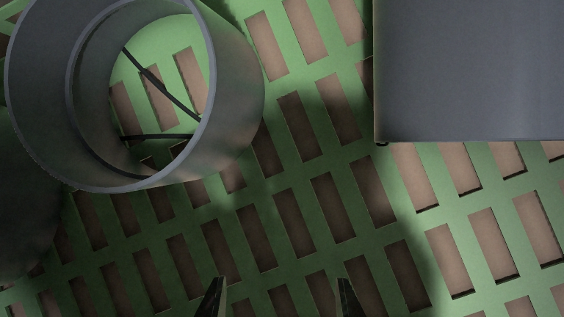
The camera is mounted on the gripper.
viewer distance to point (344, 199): 206 mm.
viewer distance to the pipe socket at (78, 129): 194 mm.
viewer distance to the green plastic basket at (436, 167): 198 mm.
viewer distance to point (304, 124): 212 mm.
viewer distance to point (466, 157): 200 mm.
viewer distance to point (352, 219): 205 mm.
